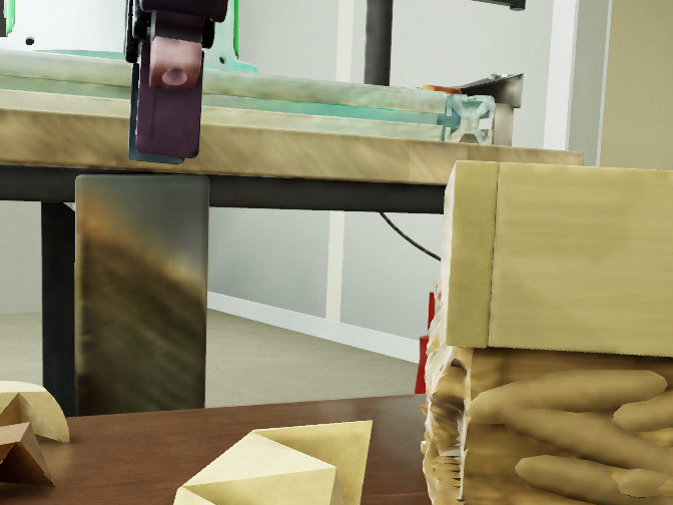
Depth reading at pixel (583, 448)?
20.2 centimeters.

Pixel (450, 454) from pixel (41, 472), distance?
16.6 centimeters.

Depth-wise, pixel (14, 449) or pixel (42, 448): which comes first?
Pixel (14, 449).

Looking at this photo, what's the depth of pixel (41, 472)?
31.5 centimeters.

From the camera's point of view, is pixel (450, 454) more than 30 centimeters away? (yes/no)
No.

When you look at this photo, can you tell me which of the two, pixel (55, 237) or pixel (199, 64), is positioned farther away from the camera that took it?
Pixel (55, 237).

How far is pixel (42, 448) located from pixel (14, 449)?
6.1 centimeters.

